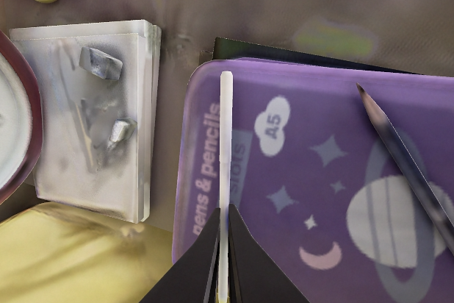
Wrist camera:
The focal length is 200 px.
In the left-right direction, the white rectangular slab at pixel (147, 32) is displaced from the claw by 3.1 inches to the left.
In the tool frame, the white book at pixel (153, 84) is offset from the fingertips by 3.1 inches to the left, 2.0 inches up and 5.3 inches forward.
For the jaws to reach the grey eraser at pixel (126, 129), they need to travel 3.7 inches to the left, 0.7 inches up and 3.5 inches forward.
